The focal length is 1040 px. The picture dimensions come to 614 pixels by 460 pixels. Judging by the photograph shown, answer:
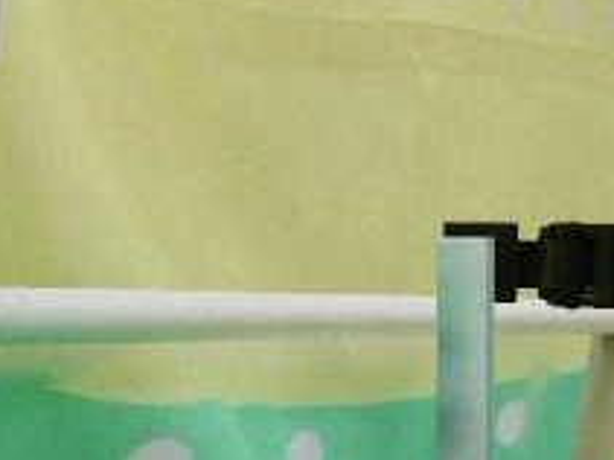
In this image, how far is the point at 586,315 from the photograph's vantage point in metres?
0.43

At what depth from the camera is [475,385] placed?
185mm

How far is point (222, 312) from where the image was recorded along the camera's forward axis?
30.6cm

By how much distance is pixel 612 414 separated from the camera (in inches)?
18.16

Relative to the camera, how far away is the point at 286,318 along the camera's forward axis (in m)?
0.32

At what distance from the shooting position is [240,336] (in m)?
0.31
